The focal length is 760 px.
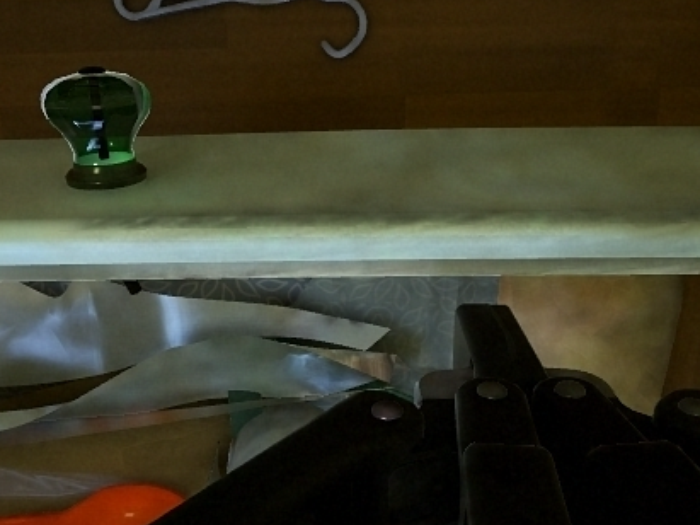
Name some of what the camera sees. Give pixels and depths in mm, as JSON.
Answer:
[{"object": "orange spoon", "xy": [121, 515], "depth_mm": 332}]

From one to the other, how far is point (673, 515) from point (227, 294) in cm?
24.3

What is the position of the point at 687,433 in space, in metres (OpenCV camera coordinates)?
(0.051, 0.026, 0.115)

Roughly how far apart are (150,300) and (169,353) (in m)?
0.024

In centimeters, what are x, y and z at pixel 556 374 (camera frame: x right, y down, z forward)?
(3.8, 2.1, 14.0)

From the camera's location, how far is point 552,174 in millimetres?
238

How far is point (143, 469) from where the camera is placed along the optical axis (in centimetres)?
33.6

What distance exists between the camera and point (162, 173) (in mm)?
252

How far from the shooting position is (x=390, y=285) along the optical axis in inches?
12.12

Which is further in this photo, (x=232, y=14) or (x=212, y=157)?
(x=232, y=14)

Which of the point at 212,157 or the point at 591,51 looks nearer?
the point at 212,157

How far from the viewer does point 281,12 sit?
36.86 inches

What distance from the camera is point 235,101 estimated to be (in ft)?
3.186

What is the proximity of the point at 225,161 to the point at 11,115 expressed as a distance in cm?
81.9

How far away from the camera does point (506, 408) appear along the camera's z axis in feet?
0.388

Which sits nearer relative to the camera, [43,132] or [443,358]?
[443,358]

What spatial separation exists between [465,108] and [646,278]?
2.442ft

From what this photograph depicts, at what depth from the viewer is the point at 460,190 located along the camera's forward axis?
22.4 cm
